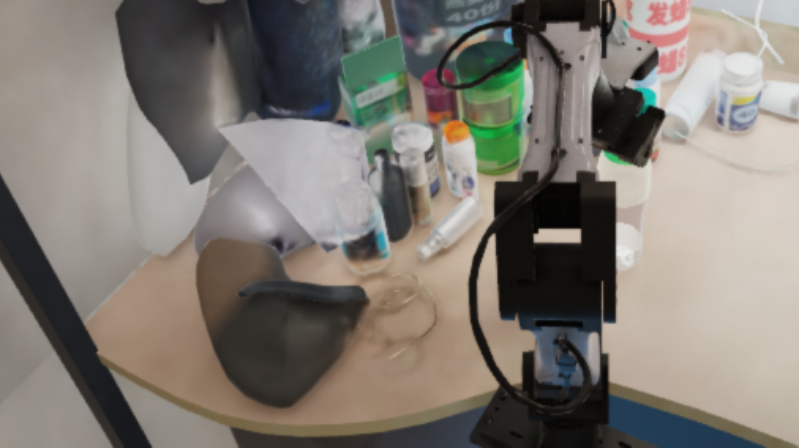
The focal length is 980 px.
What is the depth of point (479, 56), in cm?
134.3
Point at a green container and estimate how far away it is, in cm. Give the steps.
Position in the image: (496, 109)
Opposite edges: (462, 115), (525, 96)
Apparent size = √((525 − 462)² + (115 − 96)²) = 66 px
True size ≈ 9.2 cm
Depth = focal length × true size / apparent size = 980 × 9.2 / 66 = 136.6 cm
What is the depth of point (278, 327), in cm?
117.9
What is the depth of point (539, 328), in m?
0.81
